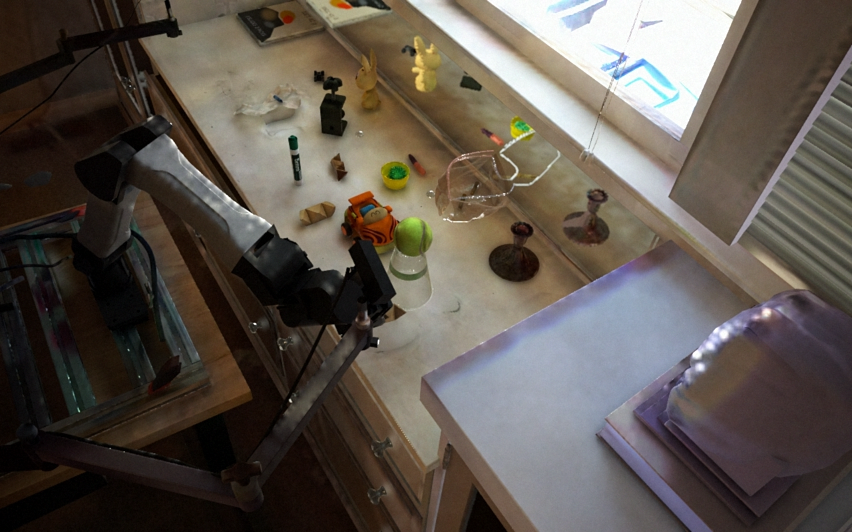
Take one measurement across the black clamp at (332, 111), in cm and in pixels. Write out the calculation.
Real size ≈ 13.1 cm
Edges: (331, 75), (334, 135)
Apparent size = sqrt((334 - 331)^2 + (135 - 75)^2) = 60 px
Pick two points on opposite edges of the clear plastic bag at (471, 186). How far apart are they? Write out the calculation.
Real size ≈ 14.4 cm
Edges: (435, 198), (505, 176)
Apparent size = sqrt((505 - 435)^2 + (198 - 176)^2) = 73 px
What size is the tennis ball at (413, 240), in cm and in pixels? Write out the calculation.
Real size ≈ 6.3 cm
Edges: (413, 217), (413, 256)
Apparent size = 256 - 217 = 39 px
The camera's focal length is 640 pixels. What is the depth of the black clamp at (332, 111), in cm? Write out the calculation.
Distance from the camera = focal length * real size / apparent size = 640 * 13.1 / 60 = 139.7 cm
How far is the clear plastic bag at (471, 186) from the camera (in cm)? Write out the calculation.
Distance from the camera = focal length * real size / apparent size = 640 * 14.4 / 73 = 126.2 cm
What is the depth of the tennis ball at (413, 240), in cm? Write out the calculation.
Distance from the camera = focal length * real size / apparent size = 640 * 6.3 / 39 = 103.4 cm
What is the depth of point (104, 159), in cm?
78.9
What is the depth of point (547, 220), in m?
1.231
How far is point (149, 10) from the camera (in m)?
1.635
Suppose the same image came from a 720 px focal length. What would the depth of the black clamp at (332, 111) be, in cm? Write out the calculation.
Distance from the camera = focal length * real size / apparent size = 720 * 13.1 / 60 = 157.2 cm
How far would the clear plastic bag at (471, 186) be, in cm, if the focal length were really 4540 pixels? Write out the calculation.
Distance from the camera = focal length * real size / apparent size = 4540 * 14.4 / 73 = 895.6 cm
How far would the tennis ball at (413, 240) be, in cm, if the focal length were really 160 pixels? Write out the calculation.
Distance from the camera = focal length * real size / apparent size = 160 * 6.3 / 39 = 25.8 cm
